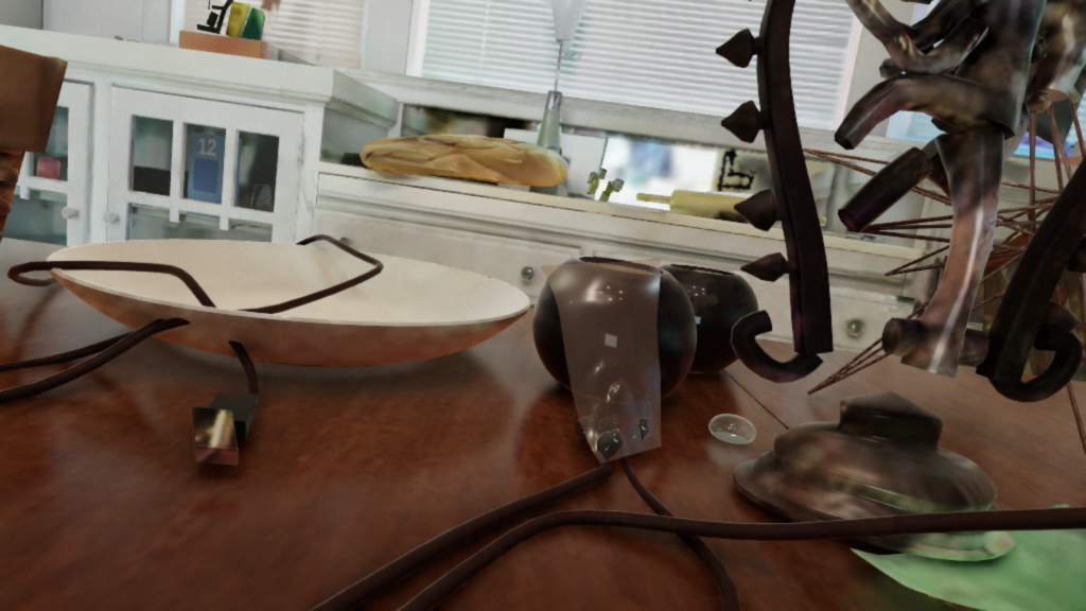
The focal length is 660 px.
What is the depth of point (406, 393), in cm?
26.4
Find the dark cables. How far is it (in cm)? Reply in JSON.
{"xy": [373, 583], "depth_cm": 13.3}
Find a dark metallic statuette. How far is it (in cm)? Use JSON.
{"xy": [990, 81], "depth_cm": 18.7}
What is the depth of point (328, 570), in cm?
14.2
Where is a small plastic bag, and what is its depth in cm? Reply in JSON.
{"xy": [613, 350], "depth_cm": 23.1}
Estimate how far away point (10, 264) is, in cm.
39.3
